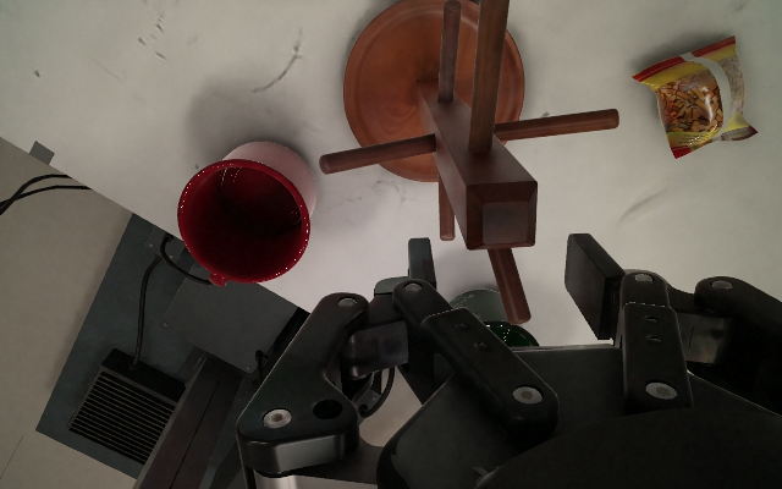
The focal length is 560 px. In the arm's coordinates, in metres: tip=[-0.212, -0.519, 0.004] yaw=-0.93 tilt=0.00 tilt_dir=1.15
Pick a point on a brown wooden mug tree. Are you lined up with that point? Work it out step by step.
Brown wooden mug tree: at (461, 55)
Spot straight below the gripper: (488, 239)
Error right in the image: about 0.019 m (measured in the arm's xy plane; from this camera angle, the point appears left of the landing spot)
Error up in the image: about 0.051 m
Image right, in the arm's axes = (cos(yaw), sin(yaw)) = (cos(-0.93), sin(-0.93)) = (0.598, -0.802)
Image up, in the arm's axes = (-sin(yaw), cos(yaw)) = (0.802, 0.598)
Move = error right * image right + error up * image up = 0.019 * (0.598, -0.802) + 0.051 * (0.802, 0.598) = (0.052, 0.015) m
Target = tip + move = (-0.212, -0.519) + (0.052, 0.015) = (-0.160, -0.504) m
Distance to move = sqrt(0.052^2 + 0.015^2) = 0.054 m
Lined up (within 0.02 m)? 0.054 >= 0.02, so no
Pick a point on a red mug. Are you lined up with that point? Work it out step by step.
Red mug: at (253, 207)
Spot straight below the gripper: (488, 239)
Error right in the image: about -0.167 m
Error up in the image: about -0.072 m (measured in the arm's xy plane; from this camera angle, the point appears above the landing spot)
Image right, in the arm's axes = (cos(yaw), sin(yaw)) = (cos(-0.93), sin(-0.93)) = (0.598, -0.802)
Image up, in the arm's axes = (-sin(yaw), cos(yaw)) = (0.802, 0.598)
Move = error right * image right + error up * image up = -0.167 * (0.598, -0.802) + (-0.072) * (0.802, 0.598) = (-0.158, 0.091) m
Target = tip + move = (-0.212, -0.519) + (-0.158, 0.091) = (-0.370, -0.428) m
Distance to move = sqrt((-0.158)^2 + 0.091^2) = 0.182 m
Lined up (within 0.02 m)? 0.182 >= 0.02, so no
